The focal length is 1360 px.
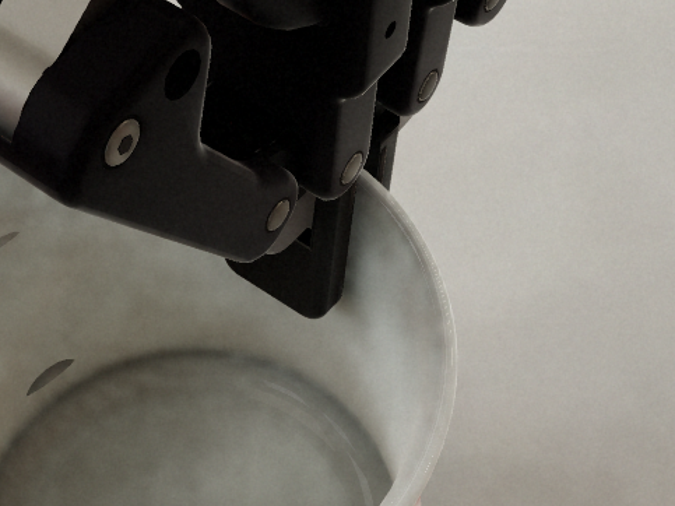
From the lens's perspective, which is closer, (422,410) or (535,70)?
(422,410)

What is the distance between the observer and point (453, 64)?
1.192ft

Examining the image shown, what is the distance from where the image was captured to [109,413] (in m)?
0.282

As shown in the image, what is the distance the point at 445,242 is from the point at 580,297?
0.036 meters

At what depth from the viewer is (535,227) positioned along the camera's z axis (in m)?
0.329

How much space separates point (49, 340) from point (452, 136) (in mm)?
132

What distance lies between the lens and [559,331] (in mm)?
312

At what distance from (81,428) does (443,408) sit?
0.112m

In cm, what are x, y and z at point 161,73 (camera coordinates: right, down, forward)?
(-1.8, -1.8, 13.6)

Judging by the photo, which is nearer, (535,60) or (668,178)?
(668,178)

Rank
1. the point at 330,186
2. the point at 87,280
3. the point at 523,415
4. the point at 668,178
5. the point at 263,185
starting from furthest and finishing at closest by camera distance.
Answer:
the point at 668,178, the point at 523,415, the point at 87,280, the point at 330,186, the point at 263,185

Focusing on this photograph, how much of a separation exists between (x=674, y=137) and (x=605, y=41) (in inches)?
1.45

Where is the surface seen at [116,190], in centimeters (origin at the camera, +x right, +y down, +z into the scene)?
(-2.3, -0.6, 14.1)

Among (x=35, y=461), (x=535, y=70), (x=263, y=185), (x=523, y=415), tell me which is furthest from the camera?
(x=535, y=70)

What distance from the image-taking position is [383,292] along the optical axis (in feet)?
0.718

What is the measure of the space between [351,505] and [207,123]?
11.3 cm

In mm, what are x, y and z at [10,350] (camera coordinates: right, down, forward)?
(-60, 18, 249)

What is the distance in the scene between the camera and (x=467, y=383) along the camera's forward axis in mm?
308

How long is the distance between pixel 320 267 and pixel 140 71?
3.54 inches

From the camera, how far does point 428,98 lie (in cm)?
21.0

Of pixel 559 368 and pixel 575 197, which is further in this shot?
pixel 575 197

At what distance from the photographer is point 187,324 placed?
275mm

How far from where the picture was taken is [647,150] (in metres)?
0.337
